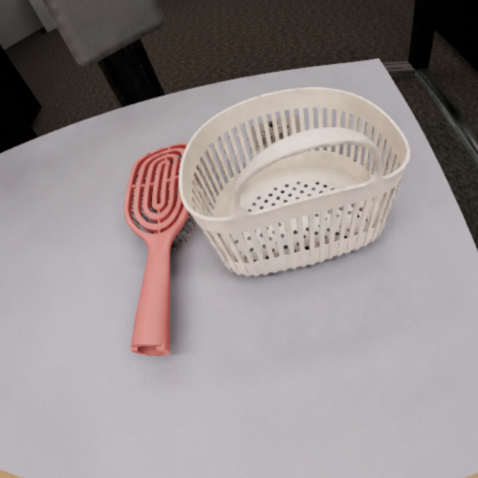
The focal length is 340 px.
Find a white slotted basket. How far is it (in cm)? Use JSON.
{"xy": [285, 144], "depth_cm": 15.1}
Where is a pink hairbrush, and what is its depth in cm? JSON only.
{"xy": [154, 310], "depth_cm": 25.5}
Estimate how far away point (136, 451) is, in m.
0.231
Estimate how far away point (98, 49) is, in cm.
45.9
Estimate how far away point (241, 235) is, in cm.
22.1
